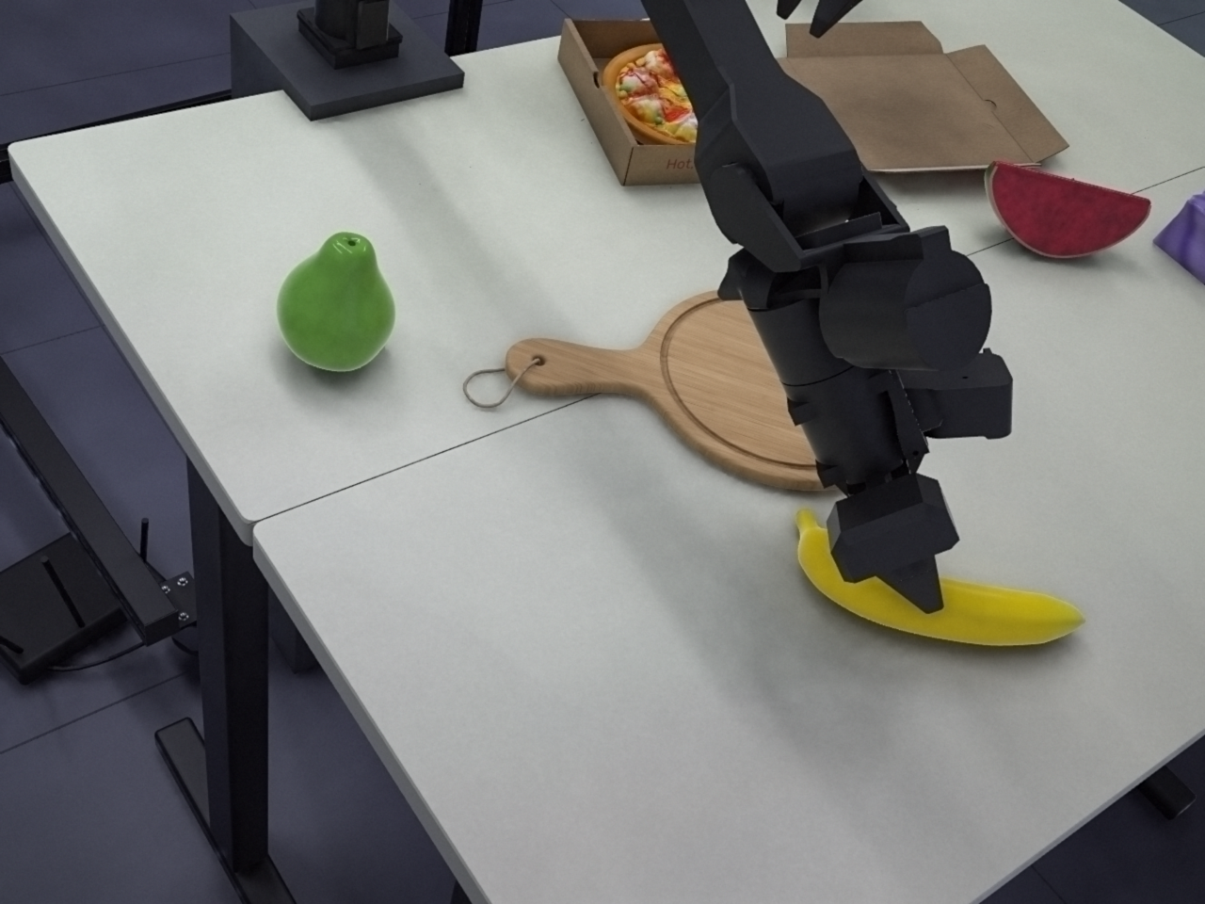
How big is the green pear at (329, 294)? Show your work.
Actual span ~ 7.3 cm
Opposite edges: (301, 261), (378, 352)
Span in pixels = sqrt((378 - 301)**2 + (352 - 261)**2) = 119 px
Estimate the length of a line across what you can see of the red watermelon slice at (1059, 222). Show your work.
Actual span ~ 6.4 cm
Opposite edges: (1052, 256), (1070, 178)
Span in pixels = sqrt((1070 - 1052)**2 + (256 - 178)**2) = 80 px
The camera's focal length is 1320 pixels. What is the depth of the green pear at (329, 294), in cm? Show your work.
Distance from the camera = focal length * actual span / span in pixels = 1320 * 7.3 / 119 = 81.0 cm
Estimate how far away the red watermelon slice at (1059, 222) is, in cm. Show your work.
Distance from the camera = focal length * actual span / span in pixels = 1320 * 6.4 / 80 = 105.6 cm
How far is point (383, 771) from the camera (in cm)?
152.1
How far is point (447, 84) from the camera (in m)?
1.082
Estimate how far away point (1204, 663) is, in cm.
81.5
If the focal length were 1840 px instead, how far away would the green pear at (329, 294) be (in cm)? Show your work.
Distance from the camera = focal length * actual span / span in pixels = 1840 * 7.3 / 119 = 112.9 cm
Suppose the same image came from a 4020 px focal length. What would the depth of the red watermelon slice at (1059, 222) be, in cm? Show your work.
Distance from the camera = focal length * actual span / span in pixels = 4020 * 6.4 / 80 = 321.6 cm
